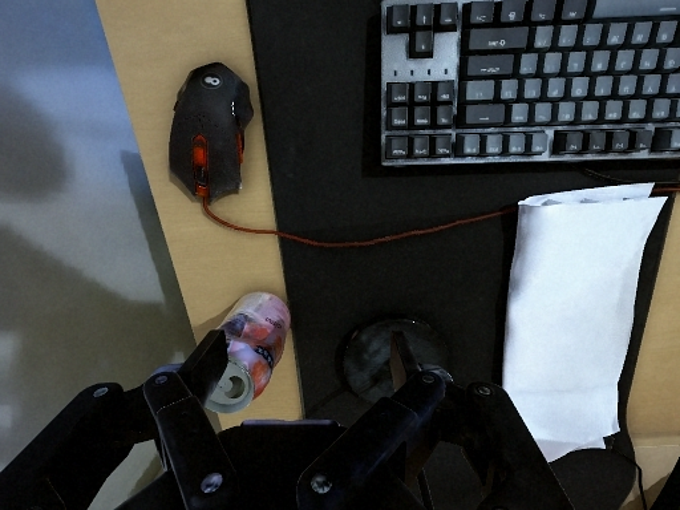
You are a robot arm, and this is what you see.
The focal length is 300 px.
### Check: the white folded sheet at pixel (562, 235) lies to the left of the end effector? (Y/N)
N

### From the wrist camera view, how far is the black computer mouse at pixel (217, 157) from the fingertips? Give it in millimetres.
Around 196 mm

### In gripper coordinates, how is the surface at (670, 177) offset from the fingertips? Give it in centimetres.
Right by 34.0 cm; up by 8.2 cm; forward by 15.3 cm

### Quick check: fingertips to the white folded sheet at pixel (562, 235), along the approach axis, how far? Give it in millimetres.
Around 129 mm

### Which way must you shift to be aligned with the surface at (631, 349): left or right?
Right

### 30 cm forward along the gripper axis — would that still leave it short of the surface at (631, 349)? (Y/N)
N

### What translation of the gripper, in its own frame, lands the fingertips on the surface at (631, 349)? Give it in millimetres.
Right by 356 mm; down by 113 mm; forward by 156 mm

